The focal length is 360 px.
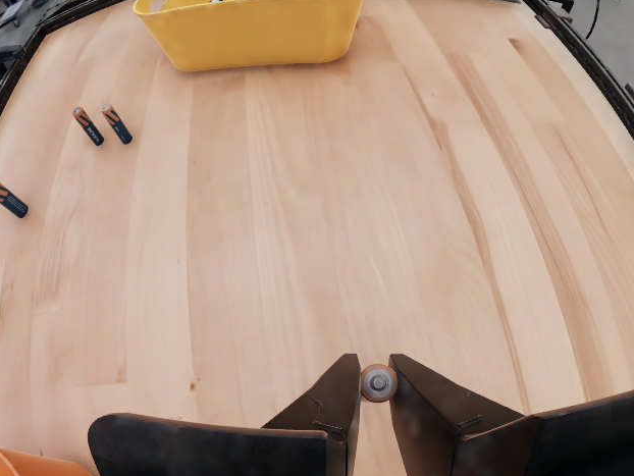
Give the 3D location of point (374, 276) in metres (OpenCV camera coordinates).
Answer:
(0.035, 0.023, 0.215)

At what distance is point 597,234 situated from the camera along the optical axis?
217 millimetres

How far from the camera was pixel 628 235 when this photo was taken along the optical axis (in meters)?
0.215

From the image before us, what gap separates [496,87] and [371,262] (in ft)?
0.700

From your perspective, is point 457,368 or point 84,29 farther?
point 84,29

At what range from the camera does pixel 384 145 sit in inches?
10.18

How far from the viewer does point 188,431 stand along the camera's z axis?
32 mm

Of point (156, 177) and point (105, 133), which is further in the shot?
point (105, 133)

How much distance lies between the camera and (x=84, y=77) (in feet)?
1.109

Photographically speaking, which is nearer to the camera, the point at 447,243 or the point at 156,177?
the point at 447,243

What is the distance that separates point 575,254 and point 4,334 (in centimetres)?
44.2

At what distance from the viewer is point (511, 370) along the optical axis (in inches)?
7.23

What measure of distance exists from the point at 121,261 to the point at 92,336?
0.186 ft

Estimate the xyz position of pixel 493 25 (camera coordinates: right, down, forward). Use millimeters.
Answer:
(198, -248, 336)

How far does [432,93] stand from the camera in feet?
0.927

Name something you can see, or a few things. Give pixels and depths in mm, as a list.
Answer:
- yellow bin (266, 29): 260 mm

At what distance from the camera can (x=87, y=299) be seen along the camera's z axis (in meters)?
0.220

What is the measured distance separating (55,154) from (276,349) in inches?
11.36
